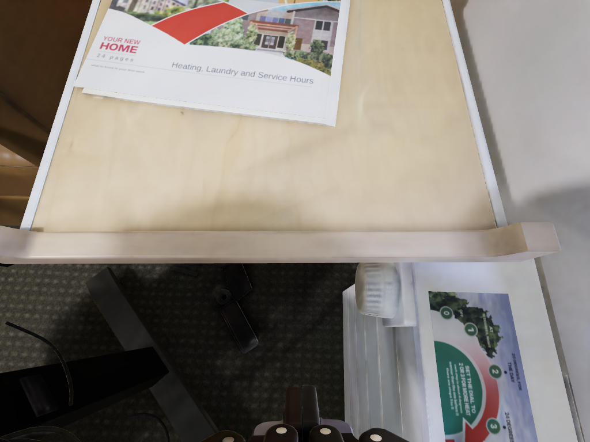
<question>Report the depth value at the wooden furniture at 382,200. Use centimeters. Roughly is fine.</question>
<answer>22 centimeters</answer>
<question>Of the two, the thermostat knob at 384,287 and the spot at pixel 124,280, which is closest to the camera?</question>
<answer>the thermostat knob at 384,287</answer>
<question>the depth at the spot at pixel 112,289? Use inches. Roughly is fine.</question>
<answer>32 inches</answer>
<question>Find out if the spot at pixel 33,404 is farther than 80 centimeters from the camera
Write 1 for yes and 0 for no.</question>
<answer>0</answer>
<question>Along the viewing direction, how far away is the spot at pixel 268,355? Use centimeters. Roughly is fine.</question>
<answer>82 centimeters</answer>
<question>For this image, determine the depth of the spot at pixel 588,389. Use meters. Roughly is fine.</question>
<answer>0.24 meters</answer>
